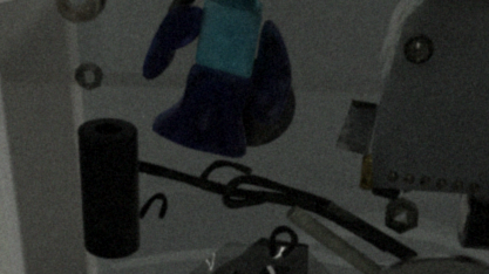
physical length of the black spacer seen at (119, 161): 1.1 inches.
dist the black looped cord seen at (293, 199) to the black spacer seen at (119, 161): 1.4 inches.
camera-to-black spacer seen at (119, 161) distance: 7.3 inches.
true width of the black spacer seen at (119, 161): 0.5 inches.
